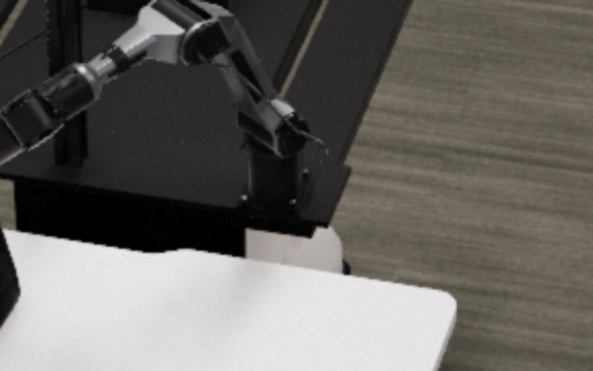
**Question:** Judging by depth only, is point <117, 288> nearer to the viewer than point <465, 268>? Reply YES or NO.
**Answer:** YES

**Question:** As seen in the photo, which lies farther from the camera: point <567, 219> or point <231, 306>?
**Answer:** point <567, 219>

**Question:** Please tell me the depth of point <96, 369> as seen from the camera. No need to be exact.
**Answer:** 14 ft

**Question:** Report the point-to-point distance between point <117, 288> and point <518, 278>. No need to be exact.
**Answer:** 5 ft

**Question:** What is the depth value of point <414, 119>? No need to be exact.
**Answer:** 20 ft

**Question:** Distance of point <518, 278> from the lens? No need to be exact.
**Answer:** 18 ft

**Question:** Point <96, 369> is how far from point <567, 219>? No need to be exact.
**Answer:** 6 ft

